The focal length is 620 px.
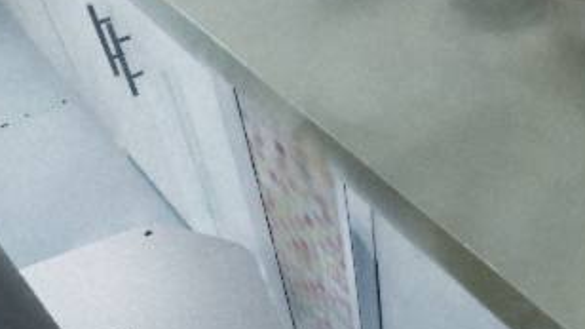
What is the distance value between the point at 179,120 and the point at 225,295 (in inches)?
12.15

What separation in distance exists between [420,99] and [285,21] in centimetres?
21.0

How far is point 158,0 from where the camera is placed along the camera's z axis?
820mm

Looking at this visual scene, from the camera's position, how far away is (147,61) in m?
1.10

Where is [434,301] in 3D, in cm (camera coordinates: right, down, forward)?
(15.0, 14.1, 64.5)

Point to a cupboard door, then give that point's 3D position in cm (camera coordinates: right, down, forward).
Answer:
[188,84], at (-14.2, -12.0, 96.0)

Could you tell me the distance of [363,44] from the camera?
2.225ft

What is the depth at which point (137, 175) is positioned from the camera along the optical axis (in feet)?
5.77

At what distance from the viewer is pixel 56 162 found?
6.039 feet

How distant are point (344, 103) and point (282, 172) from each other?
0.733 feet

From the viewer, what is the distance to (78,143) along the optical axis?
6.180ft

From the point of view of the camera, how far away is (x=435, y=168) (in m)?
0.53

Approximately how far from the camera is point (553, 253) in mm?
454

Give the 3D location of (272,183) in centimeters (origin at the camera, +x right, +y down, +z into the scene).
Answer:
(-2.0, 2.3, 87.4)
